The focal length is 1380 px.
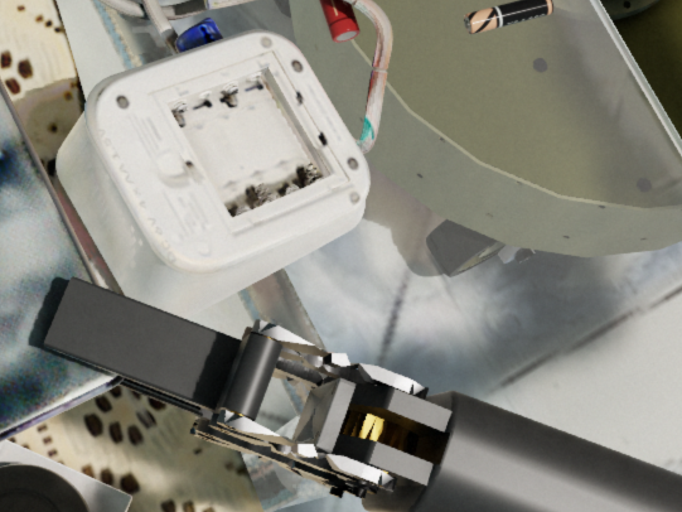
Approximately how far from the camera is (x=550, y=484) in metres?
0.415

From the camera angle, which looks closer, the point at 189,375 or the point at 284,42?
the point at 189,375

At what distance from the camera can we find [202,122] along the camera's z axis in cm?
59.5

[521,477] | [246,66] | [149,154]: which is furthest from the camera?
[246,66]

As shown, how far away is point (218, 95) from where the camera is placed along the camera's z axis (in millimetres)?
605

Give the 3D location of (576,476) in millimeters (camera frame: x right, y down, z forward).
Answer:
(71, 66, 418)

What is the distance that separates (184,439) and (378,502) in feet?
0.549

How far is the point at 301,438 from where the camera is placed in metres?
0.462

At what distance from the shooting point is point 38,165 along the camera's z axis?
44.2 centimetres

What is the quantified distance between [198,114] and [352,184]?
7.4 cm

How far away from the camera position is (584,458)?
16.62 inches

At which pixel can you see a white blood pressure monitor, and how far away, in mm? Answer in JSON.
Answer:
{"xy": [232, 117], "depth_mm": 604}

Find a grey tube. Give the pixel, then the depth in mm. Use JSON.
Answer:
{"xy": [197, 5], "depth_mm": 652}

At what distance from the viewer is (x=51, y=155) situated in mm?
631

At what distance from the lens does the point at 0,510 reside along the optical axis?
56.4 cm

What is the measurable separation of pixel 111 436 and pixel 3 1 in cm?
21.2

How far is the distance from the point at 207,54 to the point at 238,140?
0.130 feet

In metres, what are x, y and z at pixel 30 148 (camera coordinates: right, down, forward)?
(-0.100, -0.035, 0.442)

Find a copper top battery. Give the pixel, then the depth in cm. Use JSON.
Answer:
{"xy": [493, 14], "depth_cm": 66.5}

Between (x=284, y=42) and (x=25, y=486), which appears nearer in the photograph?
(x=25, y=486)
